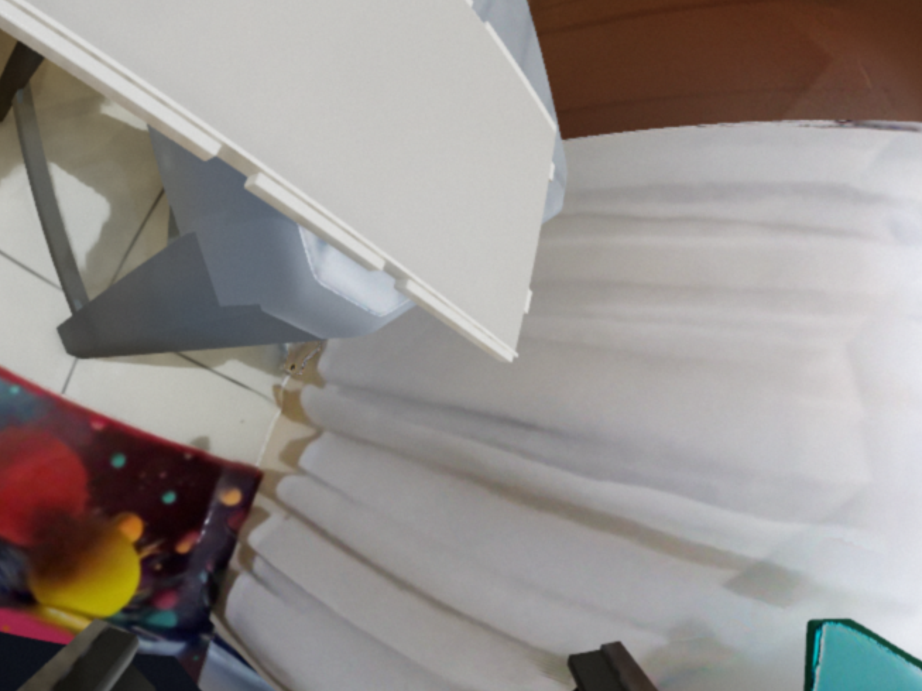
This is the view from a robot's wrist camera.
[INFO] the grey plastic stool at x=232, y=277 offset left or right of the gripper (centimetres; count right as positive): -5.7
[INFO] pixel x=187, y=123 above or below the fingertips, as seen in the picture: above
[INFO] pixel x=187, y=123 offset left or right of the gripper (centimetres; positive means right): -4.9
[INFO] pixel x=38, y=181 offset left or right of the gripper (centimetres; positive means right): -32.1
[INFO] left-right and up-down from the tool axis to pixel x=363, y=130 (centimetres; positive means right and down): (-0.2, -14.5)
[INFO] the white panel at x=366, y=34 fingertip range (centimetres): 20.3
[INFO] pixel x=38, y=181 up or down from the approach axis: up
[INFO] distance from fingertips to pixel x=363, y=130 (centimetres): 16.5
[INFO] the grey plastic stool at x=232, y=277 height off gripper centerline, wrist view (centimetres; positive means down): -9.1
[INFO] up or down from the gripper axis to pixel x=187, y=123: up
